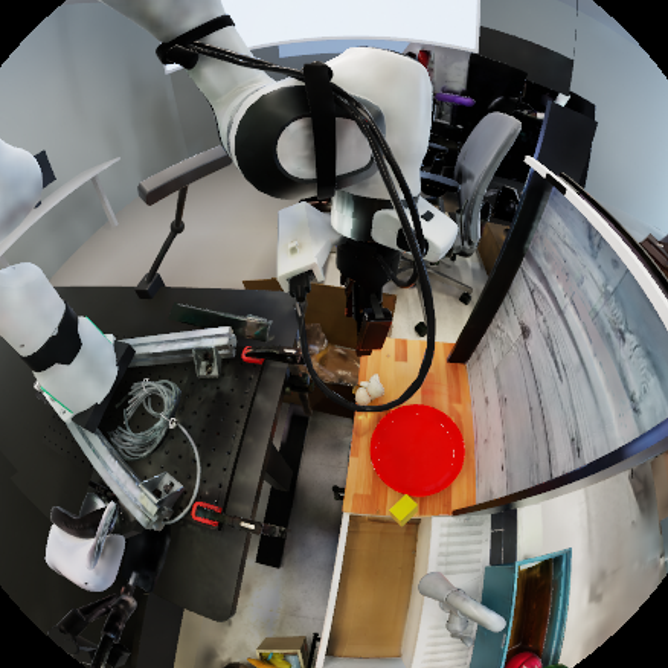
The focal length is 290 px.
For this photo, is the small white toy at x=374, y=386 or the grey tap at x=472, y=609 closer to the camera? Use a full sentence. In the comparison between the small white toy at x=374, y=386 and the grey tap at x=472, y=609, the closer to the camera is the grey tap.
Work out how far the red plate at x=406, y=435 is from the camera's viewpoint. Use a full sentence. The distance from the camera to the red plate at x=406, y=435 is 51.9 cm.
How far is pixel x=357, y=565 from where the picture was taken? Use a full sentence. From the viewpoint of this photo, pixel x=357, y=565 is 43.6 cm away.
